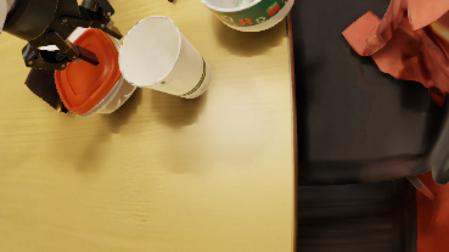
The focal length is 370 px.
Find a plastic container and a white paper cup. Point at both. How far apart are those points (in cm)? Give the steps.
Plastic container: at (112, 98), depth ≈ 49.7 cm
White paper cup: at (178, 61), depth ≈ 41.3 cm
Offset in the image plane ≈ 10.5 cm
Depth offset = 49.7 - 41.3 = 8.4 cm
Total distance = sqrt(offset in the image plane^2 + depth offset^2) = sqrt(10.5^2 + 8.4^2) = 13.4 cm
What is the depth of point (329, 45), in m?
0.72
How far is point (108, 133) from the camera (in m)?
0.56
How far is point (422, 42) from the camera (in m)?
0.53
